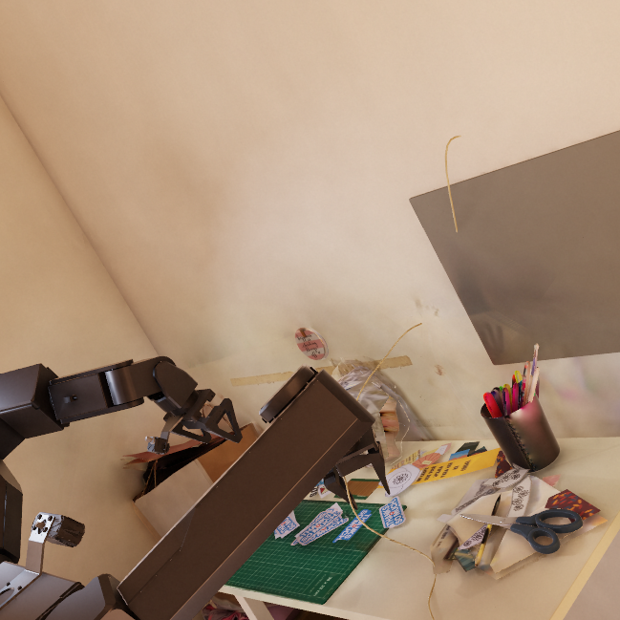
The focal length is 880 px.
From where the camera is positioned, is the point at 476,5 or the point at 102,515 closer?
the point at 476,5

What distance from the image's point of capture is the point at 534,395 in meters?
1.304

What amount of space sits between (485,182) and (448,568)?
53.0cm

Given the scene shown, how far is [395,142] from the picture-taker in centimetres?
128.7

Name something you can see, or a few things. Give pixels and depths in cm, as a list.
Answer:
- blue handled scissors (535,530): 116.0 cm
- dark grey pen cup (519,441): 130.3 cm
- yellow printed bookmark (468,464): 143.6 cm
- white edged sticker (396,518): 139.4 cm

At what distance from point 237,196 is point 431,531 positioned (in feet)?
2.221

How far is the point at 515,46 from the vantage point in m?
1.082

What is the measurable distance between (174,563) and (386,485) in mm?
488

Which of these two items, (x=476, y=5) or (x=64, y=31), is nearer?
(x=476, y=5)

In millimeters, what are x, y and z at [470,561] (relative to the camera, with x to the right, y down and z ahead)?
(214, 335, 1188)

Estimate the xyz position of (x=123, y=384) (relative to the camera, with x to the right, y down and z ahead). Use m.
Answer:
(-0.307, 0.123, 1.457)

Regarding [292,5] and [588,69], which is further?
[292,5]

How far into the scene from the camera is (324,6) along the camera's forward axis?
123.8cm

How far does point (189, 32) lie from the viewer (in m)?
1.446

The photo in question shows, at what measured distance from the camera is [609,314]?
1201 mm

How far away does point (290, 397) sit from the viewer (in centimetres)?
100.3

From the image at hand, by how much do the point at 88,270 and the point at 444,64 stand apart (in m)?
1.133

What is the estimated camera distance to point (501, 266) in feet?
4.192
